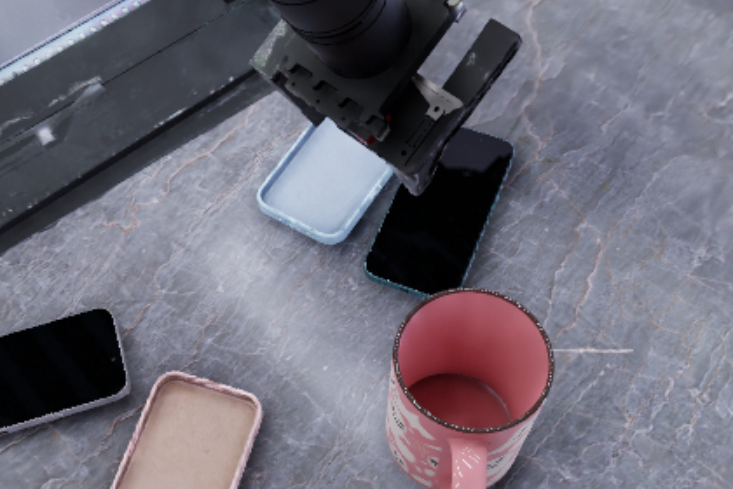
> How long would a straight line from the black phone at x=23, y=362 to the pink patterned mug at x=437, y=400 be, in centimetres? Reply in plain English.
Somewhere around 28.1cm.
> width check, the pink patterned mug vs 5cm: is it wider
Yes
